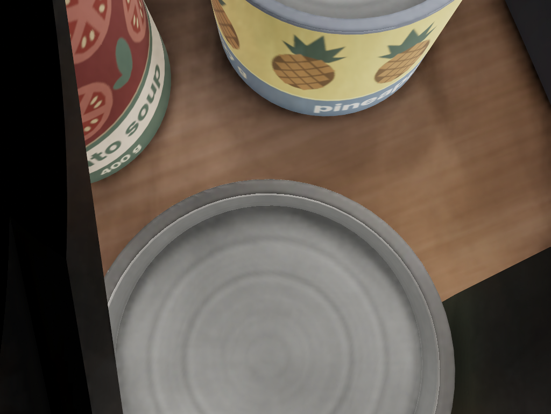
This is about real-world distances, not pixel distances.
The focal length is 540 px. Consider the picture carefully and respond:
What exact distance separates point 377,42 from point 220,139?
0.059 m

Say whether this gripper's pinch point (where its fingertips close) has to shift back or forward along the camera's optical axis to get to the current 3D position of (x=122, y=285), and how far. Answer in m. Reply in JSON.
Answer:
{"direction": "back", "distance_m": 0.020}

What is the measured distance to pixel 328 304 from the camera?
0.101m

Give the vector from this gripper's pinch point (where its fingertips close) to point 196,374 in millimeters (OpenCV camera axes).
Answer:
(-10, 4, -17)

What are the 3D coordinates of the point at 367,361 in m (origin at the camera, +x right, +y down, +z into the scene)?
(0.017, 0.029, 0.100)

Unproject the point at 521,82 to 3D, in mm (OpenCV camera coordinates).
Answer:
(70, -36, 154)

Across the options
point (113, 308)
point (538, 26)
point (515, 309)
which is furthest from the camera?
point (538, 26)

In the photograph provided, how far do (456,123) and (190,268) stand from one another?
91 mm

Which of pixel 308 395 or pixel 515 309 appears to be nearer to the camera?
pixel 515 309

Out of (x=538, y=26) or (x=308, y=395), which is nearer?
(x=308, y=395)

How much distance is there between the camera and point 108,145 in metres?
0.132

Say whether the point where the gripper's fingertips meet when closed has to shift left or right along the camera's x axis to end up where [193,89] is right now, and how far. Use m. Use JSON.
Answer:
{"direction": "left", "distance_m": 0.019}

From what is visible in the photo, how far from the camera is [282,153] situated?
15.1 centimetres

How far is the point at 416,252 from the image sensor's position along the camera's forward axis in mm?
147

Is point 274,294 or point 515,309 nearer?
point 515,309

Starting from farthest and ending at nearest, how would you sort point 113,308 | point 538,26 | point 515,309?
point 538,26 > point 113,308 > point 515,309

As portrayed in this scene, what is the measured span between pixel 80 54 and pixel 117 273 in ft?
0.132

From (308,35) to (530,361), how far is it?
69 mm

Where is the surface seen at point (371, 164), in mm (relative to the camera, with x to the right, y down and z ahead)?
(27, -12, 151)

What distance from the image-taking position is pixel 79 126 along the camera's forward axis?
0.059 feet

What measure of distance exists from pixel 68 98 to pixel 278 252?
8.7 centimetres

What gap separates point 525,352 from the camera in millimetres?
73

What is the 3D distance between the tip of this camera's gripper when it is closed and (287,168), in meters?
0.051

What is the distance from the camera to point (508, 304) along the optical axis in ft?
0.253

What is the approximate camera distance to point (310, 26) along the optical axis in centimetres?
10.1

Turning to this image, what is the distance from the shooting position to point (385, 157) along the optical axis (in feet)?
0.496
